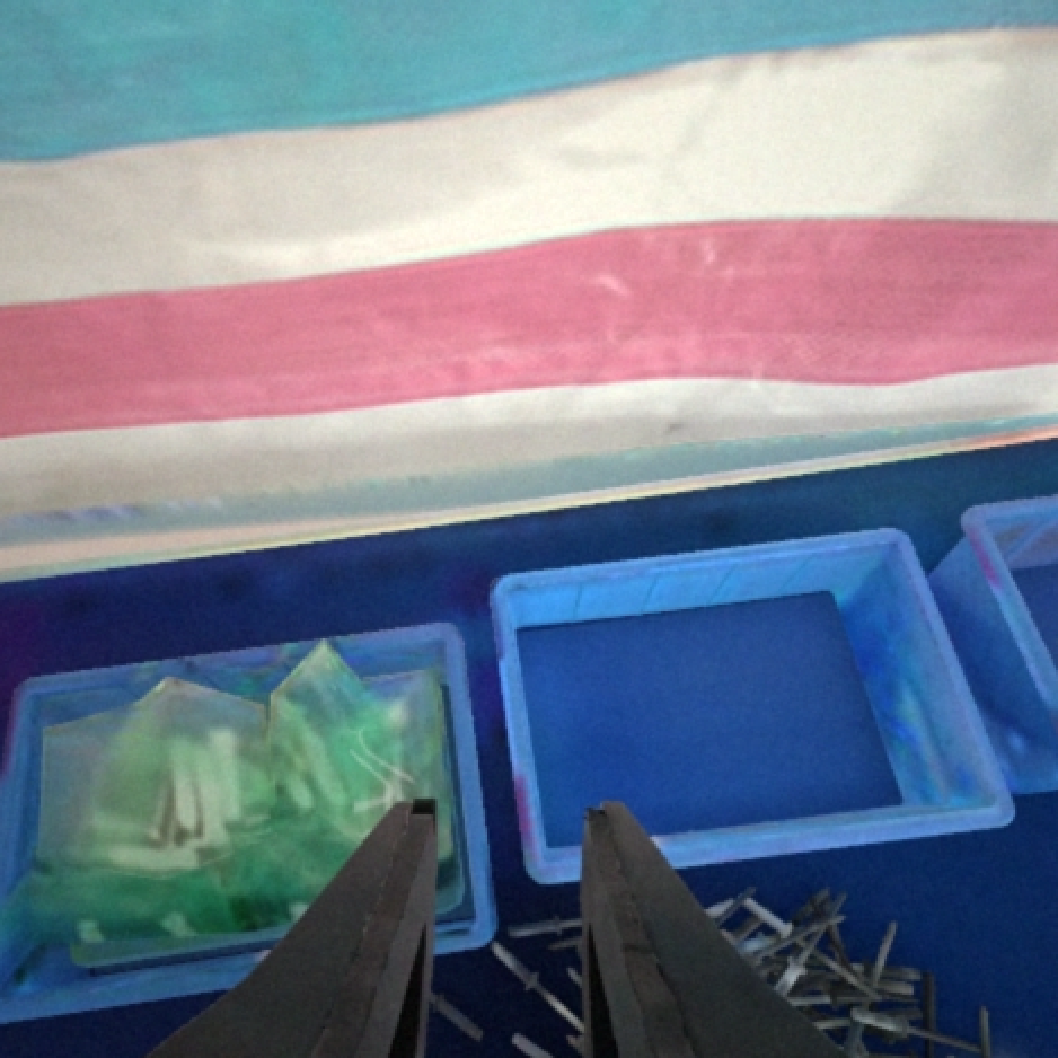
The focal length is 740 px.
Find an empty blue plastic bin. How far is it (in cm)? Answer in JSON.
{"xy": [709, 707], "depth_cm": 28.2}
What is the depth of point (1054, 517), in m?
0.266
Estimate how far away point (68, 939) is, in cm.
22.4
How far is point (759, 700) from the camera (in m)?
0.282
